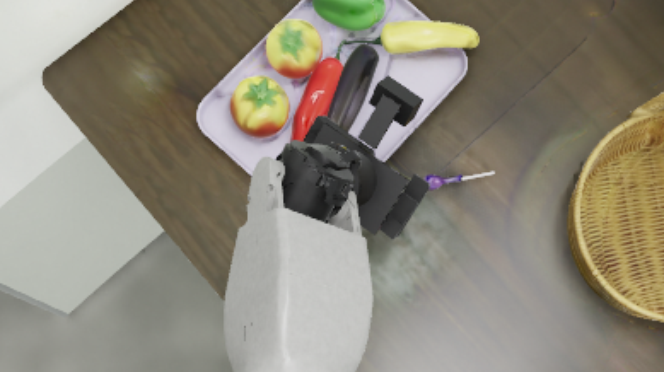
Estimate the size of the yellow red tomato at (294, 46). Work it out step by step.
True span ≈ 6.9 cm
Edge pixels: (294, 19), (294, 78)
Span in the image = 78 − 19 = 59 px
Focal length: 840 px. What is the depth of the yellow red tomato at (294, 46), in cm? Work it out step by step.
Distance = focal length × true span / span in the image = 840 × 6.9 / 59 = 98.2 cm
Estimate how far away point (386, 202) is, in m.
0.83
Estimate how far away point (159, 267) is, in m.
1.77
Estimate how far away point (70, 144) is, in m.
1.25
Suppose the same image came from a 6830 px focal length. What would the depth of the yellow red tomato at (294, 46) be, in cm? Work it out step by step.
Distance = focal length × true span / span in the image = 6830 × 6.9 / 59 = 798.8 cm
